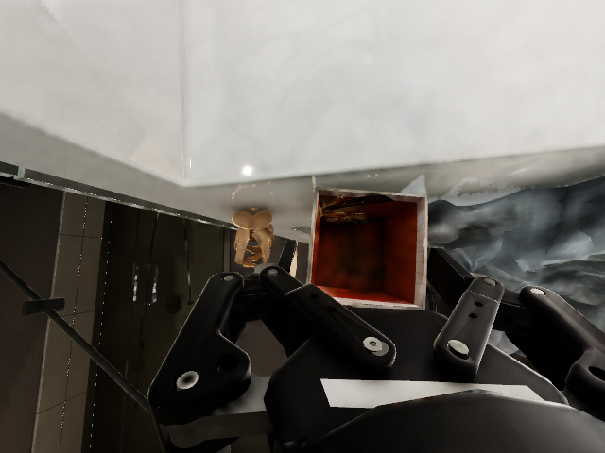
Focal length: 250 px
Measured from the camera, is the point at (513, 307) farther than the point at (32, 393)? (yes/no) no
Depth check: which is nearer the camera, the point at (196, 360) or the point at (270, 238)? point at (196, 360)
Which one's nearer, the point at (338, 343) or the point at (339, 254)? point at (338, 343)
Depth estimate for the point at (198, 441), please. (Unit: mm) 67
